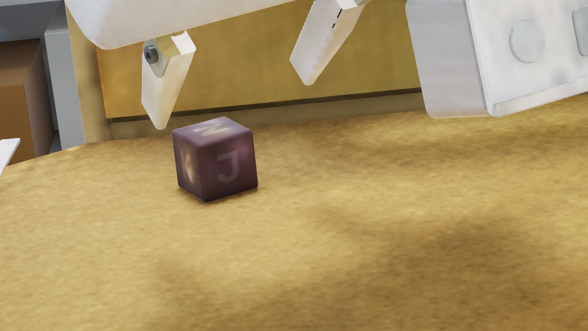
Question: Is the separation between the purple block at <229, 170> and the camera under 47 cm?
Options: No | Yes
Answer: No

Question: Which has more distance from the camera: the point at <238, 284> or the point at <452, 146>?
Options: the point at <452, 146> | the point at <238, 284>
Answer: the point at <452, 146>

Question: From the camera, how far is the point at <291, 308>?
Options: 74.5 cm | 153.7 cm | 317.1 cm
Answer: 74.5 cm

Question: Looking at this photo, is the point at <509, 16> farther from the camera than the point at <44, 166>?
Options: Yes | No
Answer: No

Question: Camera-to-point at <356, 240> range?
Options: 80.8 cm | 250.1 cm | 142.1 cm
Answer: 80.8 cm

Question: What is the true 3D distance from the point at <291, 308> to the purple block at <229, 170>?
Options: 14.3 cm | 29.5 cm
Answer: 14.3 cm

Question: Find the distance between the point at <351, 187> and the point at <238, 284>.
Options: 8.1 cm | 26.0 cm | 17.6 cm | 12.0 cm
Answer: 12.0 cm

Question: What's the distance to the point at <351, 187> from the camera position?
Options: 39.8 cm | 8.3 cm | 87.3 cm | 18.1 cm
Answer: 87.3 cm

